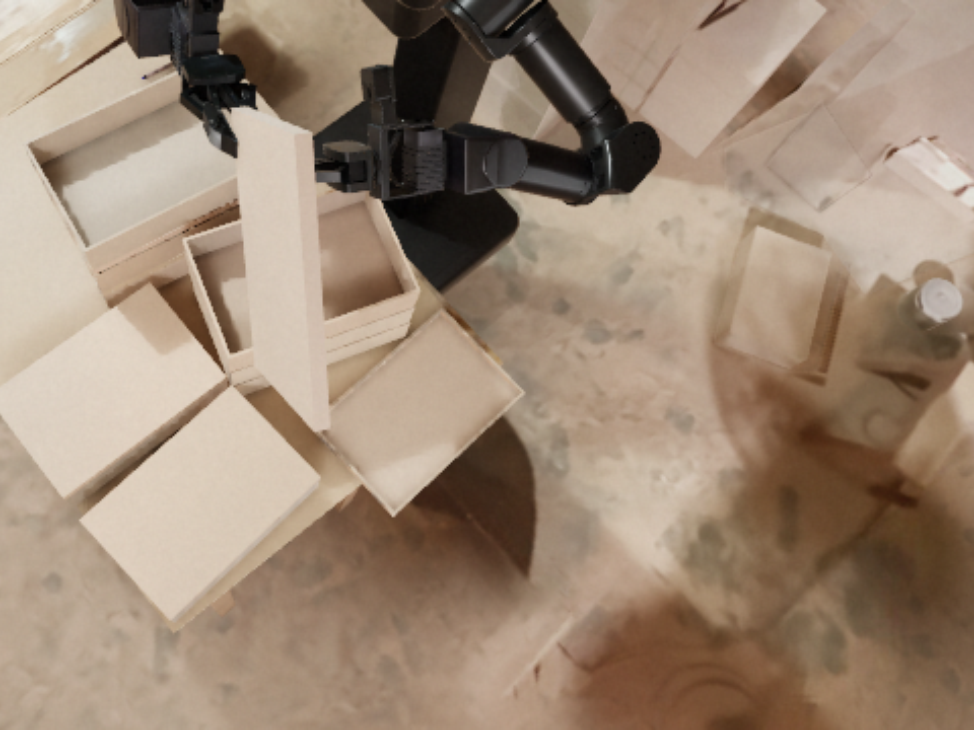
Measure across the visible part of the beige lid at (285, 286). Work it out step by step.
True size ≈ 36.2 cm
Opposite edges: (270, 115), (297, 413)
Apparent size = √((297 - 270)² + (413 - 115)²) = 299 px
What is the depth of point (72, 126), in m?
1.733
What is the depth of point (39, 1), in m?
2.136
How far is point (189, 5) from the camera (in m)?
1.303
